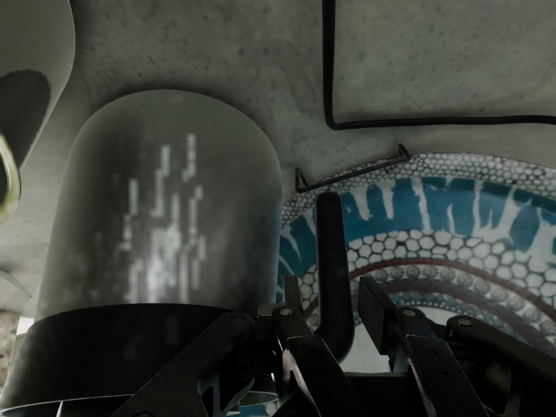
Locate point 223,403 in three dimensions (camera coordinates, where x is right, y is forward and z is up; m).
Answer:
(-0.018, 0.104, -0.066)

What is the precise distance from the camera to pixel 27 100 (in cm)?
11.8

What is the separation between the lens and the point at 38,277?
16.35 inches

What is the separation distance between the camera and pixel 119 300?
129mm

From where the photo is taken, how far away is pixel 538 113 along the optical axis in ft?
0.802

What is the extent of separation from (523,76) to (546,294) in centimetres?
16.3

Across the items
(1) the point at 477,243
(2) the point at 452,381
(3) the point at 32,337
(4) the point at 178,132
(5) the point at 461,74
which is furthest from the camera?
(1) the point at 477,243

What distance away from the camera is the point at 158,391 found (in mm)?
79

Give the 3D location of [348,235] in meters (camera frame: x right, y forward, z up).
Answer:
(0.066, 0.289, -0.025)

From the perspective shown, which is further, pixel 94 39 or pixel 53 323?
pixel 94 39

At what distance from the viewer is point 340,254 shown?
0.187m

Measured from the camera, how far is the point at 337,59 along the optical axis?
195mm

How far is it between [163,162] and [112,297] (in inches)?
2.76

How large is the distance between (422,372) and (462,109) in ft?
0.720

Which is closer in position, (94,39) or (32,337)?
(32,337)

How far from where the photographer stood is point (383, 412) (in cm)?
7.8
